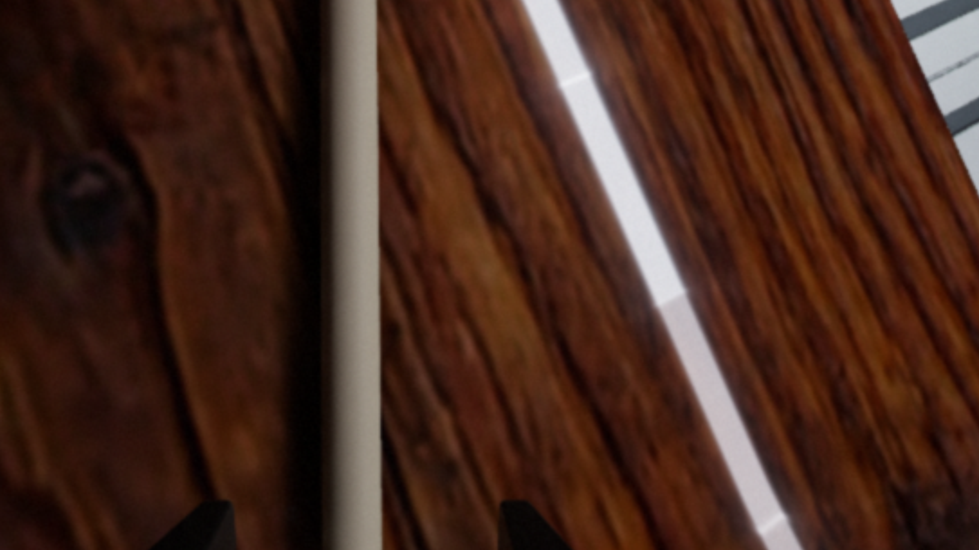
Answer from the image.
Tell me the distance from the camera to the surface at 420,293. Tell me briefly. From the lens, the surface at 420,293 is about 188mm away.
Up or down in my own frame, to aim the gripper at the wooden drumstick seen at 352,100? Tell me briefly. You'd move up.
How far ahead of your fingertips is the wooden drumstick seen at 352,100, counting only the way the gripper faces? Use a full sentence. For the fingertips to be even with the wooden drumstick seen at 352,100, the arm must advance 87mm.
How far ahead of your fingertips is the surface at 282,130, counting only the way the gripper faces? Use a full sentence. Along the tool axis, the surface at 282,130 sits beyond the tool tip by 96mm.
